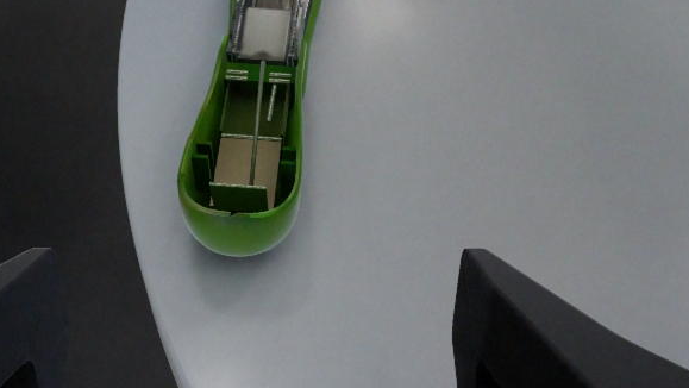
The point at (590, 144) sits 22.8 cm from the camera.
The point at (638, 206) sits 21.7 cm from the camera.
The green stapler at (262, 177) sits 19.8 cm from the camera.
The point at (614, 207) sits 21.7 cm from the camera.
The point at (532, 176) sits 22.1 cm from the camera.
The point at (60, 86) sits 58.9 cm from the camera.
